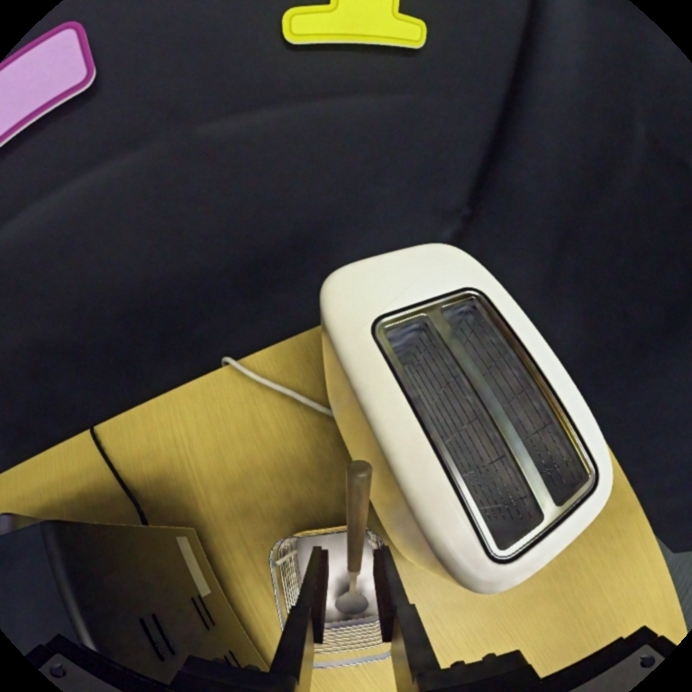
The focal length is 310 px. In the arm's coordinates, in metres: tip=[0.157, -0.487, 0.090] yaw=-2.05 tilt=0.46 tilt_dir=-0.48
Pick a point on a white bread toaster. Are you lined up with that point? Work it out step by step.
White bread toaster: at (460, 511)
Spot straight below the gripper: (349, 549)
Error right in the picture ≈ 0.051 m
Error up in the picture ≈ 0.021 m
Picture right, in the arm's axes = (cos(yaw), sin(yaw)) = (cos(-2.05), sin(-2.05)) = (-0.461, -0.887)
Picture up, in the arm's axes = (-sin(yaw), cos(yaw)) = (0.887, -0.461)
Move = error right × picture right + error up × picture up = 0.051 × (-0.461, -0.887) + 0.021 × (0.887, -0.461) = (-0.005, -0.055) m
Goal = tip + move = (0.157, -0.487) + (-0.005, -0.055) = (0.152, -0.542) m
Length of the move = √((-0.005)² + (-0.055)²) = 0.055 m
Lined up (within 0.02 m)? 0.055 ≥ 0.02, so no
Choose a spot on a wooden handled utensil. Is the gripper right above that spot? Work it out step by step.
Wooden handled utensil: at (363, 474)
Spot straight below the gripper: (349, 549)
Error right in the picture ≈ 0.006 m
Error up in the picture ≈ 0.043 m
Picture right, in the arm's axes = (cos(yaw), sin(yaw)) = (cos(-2.05), sin(-2.05)) = (-0.461, -0.887)
Picture up, in the arm's axes = (-sin(yaw), cos(yaw)) = (0.887, -0.461)
Move = error right × picture right + error up × picture up = 0.006 × (-0.461, -0.887) + 0.043 × (0.887, -0.461) = (0.035, -0.025) m
Goal = tip + move = (0.157, -0.487) + (0.035, -0.025) = (0.192, -0.512) m
Length of the move = √(0.035² + (-0.025)²) = 0.043 m
Lined up (within 0.02 m)? 0.043 ≥ 0.02, so no
